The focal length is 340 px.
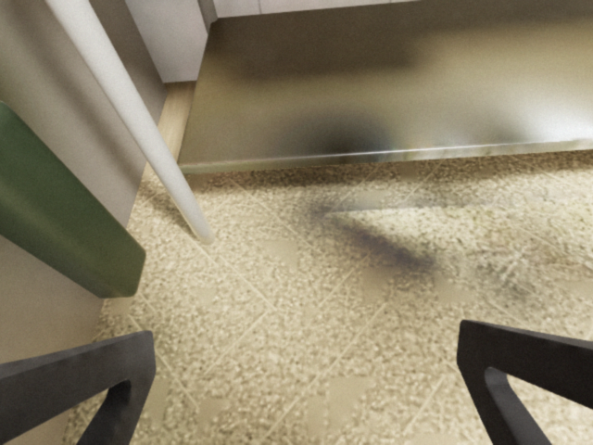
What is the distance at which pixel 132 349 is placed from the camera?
8.7 centimetres

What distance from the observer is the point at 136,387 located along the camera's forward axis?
0.293ft

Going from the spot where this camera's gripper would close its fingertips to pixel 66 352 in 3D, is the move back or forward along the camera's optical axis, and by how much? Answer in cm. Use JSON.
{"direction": "back", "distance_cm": 3.2}

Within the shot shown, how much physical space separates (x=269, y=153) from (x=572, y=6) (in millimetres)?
826

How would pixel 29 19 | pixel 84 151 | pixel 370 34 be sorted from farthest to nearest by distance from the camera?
pixel 370 34
pixel 84 151
pixel 29 19

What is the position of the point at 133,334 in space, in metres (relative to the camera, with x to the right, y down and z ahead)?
(-0.043, 0.030, 0.091)

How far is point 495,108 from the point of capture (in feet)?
2.122

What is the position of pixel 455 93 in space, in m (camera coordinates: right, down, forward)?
(0.316, -0.258, 0.680)

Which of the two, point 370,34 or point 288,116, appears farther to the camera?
point 370,34

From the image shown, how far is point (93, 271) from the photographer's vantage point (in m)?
0.610

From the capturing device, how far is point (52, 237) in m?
0.515

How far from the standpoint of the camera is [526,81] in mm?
683

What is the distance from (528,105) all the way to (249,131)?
1.745ft

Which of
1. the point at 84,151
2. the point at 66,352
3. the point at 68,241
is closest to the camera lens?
the point at 66,352

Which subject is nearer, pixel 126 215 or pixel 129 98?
pixel 129 98

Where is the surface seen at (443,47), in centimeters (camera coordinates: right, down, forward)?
(32.9, -39.2, 76.6)

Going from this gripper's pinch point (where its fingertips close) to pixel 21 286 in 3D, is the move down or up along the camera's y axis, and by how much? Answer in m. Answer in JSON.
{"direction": "down", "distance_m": 0.062}

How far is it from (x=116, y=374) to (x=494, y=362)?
8.9 centimetres

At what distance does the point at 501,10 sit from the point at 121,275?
1056mm

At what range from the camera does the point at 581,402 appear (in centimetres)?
5.8

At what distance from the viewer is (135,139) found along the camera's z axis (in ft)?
1.701

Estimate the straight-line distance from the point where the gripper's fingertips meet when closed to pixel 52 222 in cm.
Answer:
54.4

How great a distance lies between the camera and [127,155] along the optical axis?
85.4 cm

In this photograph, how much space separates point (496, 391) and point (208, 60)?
0.882 m

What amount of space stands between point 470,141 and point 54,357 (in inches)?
26.38

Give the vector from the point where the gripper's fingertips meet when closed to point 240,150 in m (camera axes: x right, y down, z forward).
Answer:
(-0.108, -0.171, 0.540)

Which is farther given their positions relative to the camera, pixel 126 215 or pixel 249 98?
pixel 126 215
